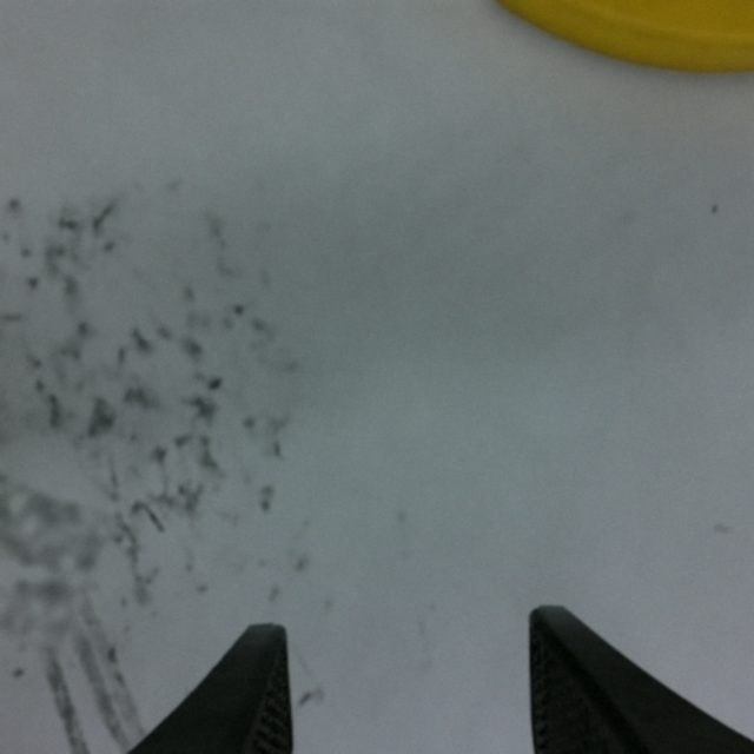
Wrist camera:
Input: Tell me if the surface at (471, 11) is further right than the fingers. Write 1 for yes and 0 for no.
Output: 1
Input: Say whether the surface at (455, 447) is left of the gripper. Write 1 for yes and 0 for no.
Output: 0
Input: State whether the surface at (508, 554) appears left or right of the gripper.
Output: right
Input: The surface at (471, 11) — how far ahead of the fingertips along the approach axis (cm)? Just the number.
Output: 14.1
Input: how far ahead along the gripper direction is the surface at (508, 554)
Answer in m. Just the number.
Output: 0.084
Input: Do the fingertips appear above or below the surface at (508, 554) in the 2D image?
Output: below
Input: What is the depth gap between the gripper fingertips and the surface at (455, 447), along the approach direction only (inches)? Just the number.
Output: 3.7
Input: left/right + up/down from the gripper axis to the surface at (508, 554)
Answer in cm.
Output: right by 3.2, then down by 2.3
